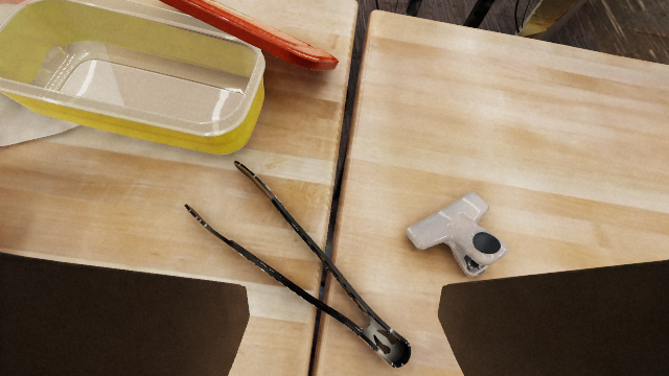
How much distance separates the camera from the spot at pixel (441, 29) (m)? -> 0.390 meters
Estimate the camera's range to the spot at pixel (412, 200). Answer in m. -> 0.297 meters
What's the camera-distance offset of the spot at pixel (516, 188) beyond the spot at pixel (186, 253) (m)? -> 0.054 meters
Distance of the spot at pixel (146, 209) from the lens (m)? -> 0.270 meters
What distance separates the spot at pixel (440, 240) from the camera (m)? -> 0.262 meters
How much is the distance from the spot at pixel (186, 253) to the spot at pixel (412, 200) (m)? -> 0.224 meters
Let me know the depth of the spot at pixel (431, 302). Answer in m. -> 0.263 meters
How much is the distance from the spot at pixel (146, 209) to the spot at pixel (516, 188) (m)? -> 0.381 meters
